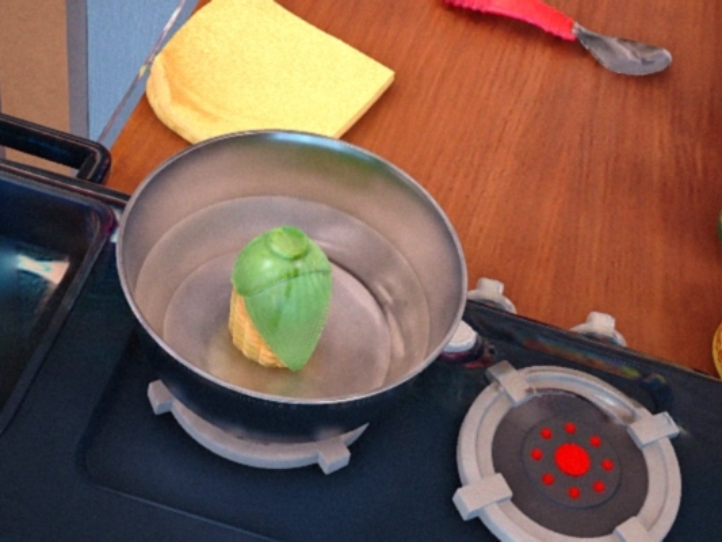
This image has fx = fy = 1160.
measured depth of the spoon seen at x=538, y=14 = 63.2 centimetres
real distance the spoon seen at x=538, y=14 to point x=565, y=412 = 28.2 centimetres
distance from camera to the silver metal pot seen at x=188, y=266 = 43.3 centimetres
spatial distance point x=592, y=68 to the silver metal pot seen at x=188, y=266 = 29.8 centimetres
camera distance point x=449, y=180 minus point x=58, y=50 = -105.5 centimetres
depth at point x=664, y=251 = 55.4 centimetres
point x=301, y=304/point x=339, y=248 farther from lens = Point x=339, y=248
